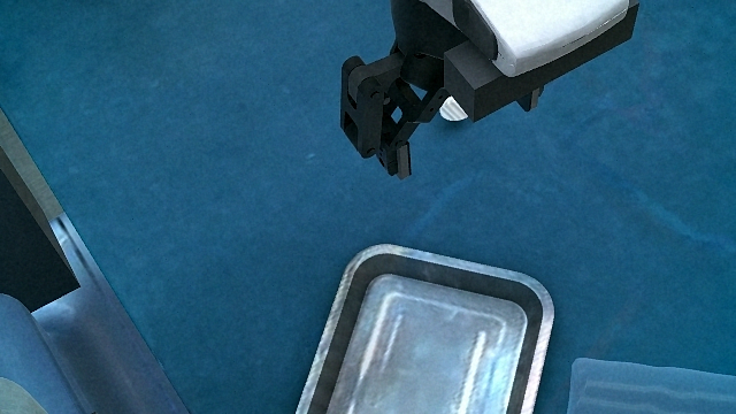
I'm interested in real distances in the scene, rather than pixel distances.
dist pixel column 437, row 236 to pixel column 32, row 234: 0.524 m
estimated depth of pixel column 202, row 10: 1.103 m
pixel column 649, row 24 depth estimate: 1.050 m
camera-to-pixel column 437, row 236 distance: 0.934 m
depth of pixel column 623, row 48: 1.036 m
